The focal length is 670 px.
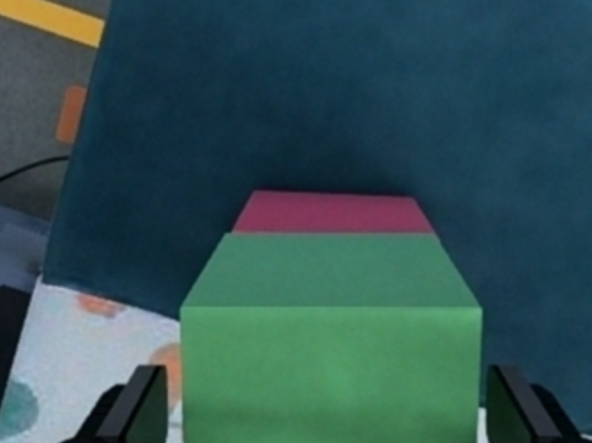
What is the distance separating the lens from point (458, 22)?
0.28m

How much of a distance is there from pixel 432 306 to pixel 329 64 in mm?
152

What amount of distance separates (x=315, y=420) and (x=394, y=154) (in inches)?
5.96

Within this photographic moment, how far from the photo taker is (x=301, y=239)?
0.713ft

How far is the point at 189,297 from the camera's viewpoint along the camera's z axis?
165mm

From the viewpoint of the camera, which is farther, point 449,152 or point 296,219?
point 449,152

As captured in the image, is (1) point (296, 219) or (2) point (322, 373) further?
(1) point (296, 219)

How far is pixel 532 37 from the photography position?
275 millimetres

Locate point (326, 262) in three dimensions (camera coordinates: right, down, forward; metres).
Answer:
(0.009, 0.011, 0.192)

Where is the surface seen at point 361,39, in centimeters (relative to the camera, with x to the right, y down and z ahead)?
(2.8, -7.7, 27.8)

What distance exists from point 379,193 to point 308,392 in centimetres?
14.5

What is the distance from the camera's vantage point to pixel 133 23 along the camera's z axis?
281 millimetres

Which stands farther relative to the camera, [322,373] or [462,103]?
[462,103]

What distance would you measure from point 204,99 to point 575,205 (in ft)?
0.55

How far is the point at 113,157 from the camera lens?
0.29m

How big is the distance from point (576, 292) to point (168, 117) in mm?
196

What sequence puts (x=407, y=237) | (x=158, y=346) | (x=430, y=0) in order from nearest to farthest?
(x=407, y=237), (x=430, y=0), (x=158, y=346)

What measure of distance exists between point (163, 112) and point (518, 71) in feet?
0.51

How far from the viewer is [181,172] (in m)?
0.29

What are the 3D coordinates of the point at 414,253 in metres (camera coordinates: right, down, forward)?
(0.035, 0.009, 0.200)

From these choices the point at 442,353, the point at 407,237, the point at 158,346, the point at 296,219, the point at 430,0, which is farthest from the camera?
the point at 158,346

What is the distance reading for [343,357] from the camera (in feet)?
0.52

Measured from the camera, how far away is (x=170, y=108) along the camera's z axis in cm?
28.9
